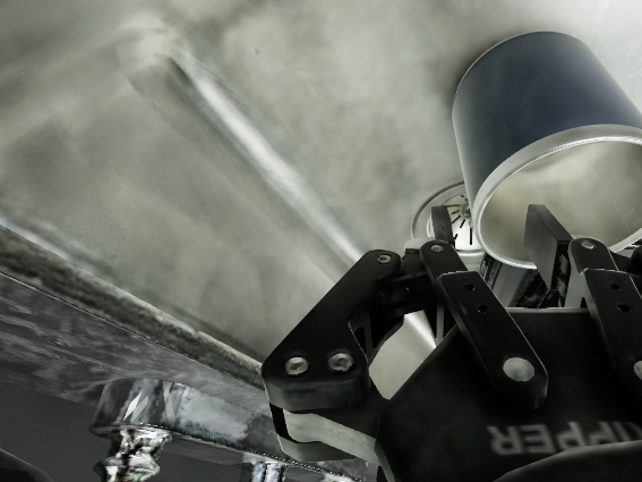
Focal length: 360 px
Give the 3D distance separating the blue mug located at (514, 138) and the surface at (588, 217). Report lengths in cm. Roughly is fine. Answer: Taking depth into account, the blue mug located at (514, 138) and the surface at (588, 217) are 9 cm apart.
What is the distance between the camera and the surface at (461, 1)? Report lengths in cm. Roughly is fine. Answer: The surface at (461, 1) appears at a camera distance of 17 cm.
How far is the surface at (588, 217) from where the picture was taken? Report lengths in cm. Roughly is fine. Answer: The surface at (588, 217) lies at roughly 18 cm from the camera.
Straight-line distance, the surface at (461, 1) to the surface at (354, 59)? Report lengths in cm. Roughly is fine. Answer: The segment joining the surface at (461, 1) and the surface at (354, 59) has a length of 7 cm.
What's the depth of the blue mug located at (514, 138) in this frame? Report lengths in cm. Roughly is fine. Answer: The distance from the camera to the blue mug located at (514, 138) is 14 cm.
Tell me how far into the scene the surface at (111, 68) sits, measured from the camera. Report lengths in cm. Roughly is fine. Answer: The depth of the surface at (111, 68) is 18 cm.
